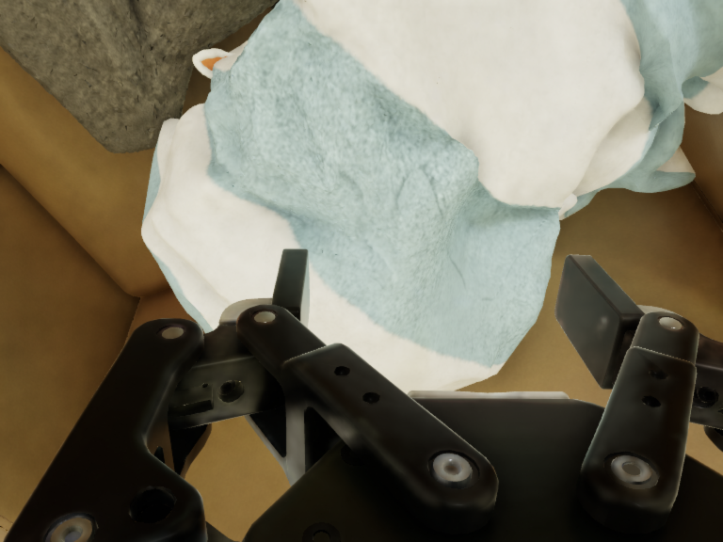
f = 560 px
[request] Estimate depth: the spot at pixel [278, 149]. Measure in inches.
[reply] 9.2 inches
[request] Where along the depth axis is the spot at pixel [719, 490], counting from the camera (inches)?
[reply] 3.3 inches
[request] Tell which is farther away: the spot at pixel [610, 231] or the spot at pixel [361, 49].
[reply] the spot at pixel [610, 231]
[request] the depth at the spot at pixel [696, 524] (inches)?
[reply] 3.1 inches
[request] Compute the depth of the spot at pixel [183, 410] in camera coordinates. Measure in inches.
[reply] 4.7 inches
[request] Compute the depth of the spot at pixel [659, 529] in camera coordinates. Measure in inches.
[reply] 3.1 inches
